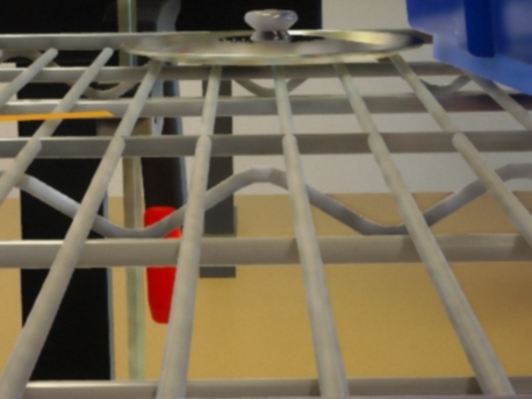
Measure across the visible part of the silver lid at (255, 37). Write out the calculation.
Physical size ≈ 8.8 cm
Edges: (153, 37), (414, 37)
Size in the image = 414 - 153 = 261 px
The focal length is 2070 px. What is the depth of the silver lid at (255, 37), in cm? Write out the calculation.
Distance from the camera = focal length × physical size / size in the image = 2070 × 8.8 / 261 = 69.8 cm
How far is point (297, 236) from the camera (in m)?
0.357
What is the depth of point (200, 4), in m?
0.943
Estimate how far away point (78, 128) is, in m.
1.915
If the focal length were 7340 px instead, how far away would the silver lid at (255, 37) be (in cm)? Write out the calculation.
Distance from the camera = focal length × physical size / size in the image = 7340 × 8.8 / 261 = 247.5 cm
